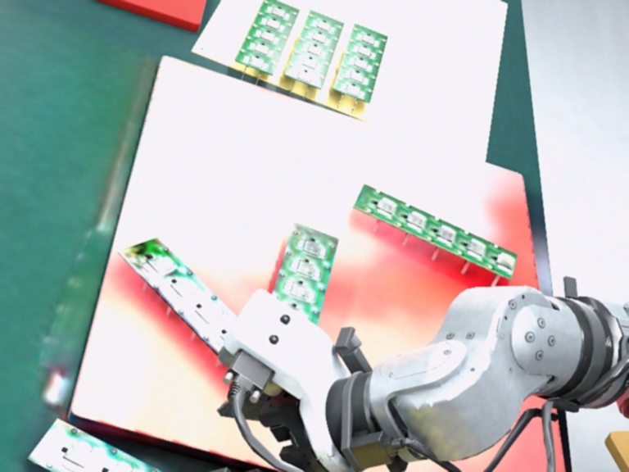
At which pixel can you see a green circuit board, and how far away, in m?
[481,255], 1.098 m

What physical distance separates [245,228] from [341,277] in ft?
0.308

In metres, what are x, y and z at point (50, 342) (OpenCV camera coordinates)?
(-0.194, 0.078, 0.901)

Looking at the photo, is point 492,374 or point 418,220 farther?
point 418,220

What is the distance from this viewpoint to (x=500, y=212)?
3.984 ft

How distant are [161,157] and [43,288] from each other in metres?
0.205

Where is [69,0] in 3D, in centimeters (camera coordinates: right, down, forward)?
(-25.4, -24.4, 126.9)

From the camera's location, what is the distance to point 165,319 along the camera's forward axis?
942mm

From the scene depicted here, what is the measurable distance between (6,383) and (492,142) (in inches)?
26.14

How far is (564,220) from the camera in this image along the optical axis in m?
2.659

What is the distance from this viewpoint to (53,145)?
1.078m

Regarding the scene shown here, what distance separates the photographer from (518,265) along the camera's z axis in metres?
1.156

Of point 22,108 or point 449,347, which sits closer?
point 449,347

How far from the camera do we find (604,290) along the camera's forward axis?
250.5 cm

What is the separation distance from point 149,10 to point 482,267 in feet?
1.521

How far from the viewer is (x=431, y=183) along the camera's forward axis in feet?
3.981

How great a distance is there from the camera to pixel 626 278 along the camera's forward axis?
8.417ft

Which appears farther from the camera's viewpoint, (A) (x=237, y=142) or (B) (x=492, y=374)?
(A) (x=237, y=142)
